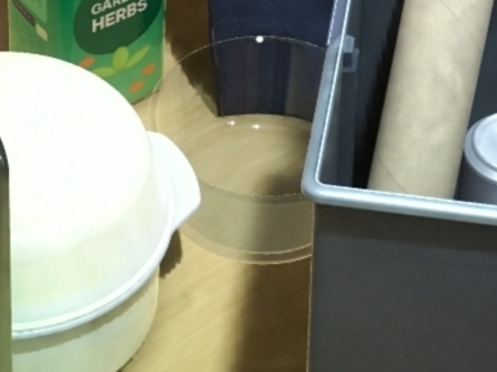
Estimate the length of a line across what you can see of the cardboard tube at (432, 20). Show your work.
Physical size ≈ 4.6 cm
Opposite edges: (401, 13), (486, 32)
Size in the image = √((486 - 401)² + (32 - 13)²) = 87 px
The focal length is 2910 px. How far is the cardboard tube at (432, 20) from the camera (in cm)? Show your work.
Depth = focal length × physical size / size in the image = 2910 × 4.6 / 87 = 153.9 cm
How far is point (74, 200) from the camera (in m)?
1.694
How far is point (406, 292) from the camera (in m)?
1.471
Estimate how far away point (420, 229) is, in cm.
143.8
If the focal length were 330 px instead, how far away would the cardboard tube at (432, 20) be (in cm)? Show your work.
Depth = focal length × physical size / size in the image = 330 × 4.6 / 87 = 17.4 cm
